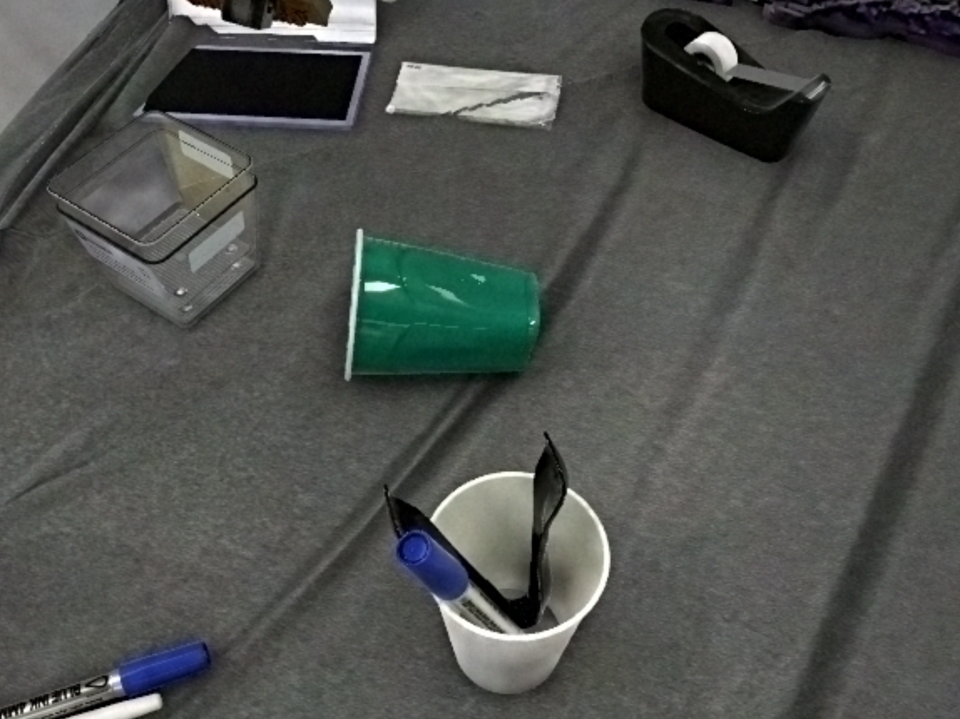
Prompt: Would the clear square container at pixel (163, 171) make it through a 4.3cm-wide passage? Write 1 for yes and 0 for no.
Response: 0

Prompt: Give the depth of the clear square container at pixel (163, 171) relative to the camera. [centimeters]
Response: 69.3

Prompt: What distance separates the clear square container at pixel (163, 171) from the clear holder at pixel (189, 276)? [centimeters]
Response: 10.9

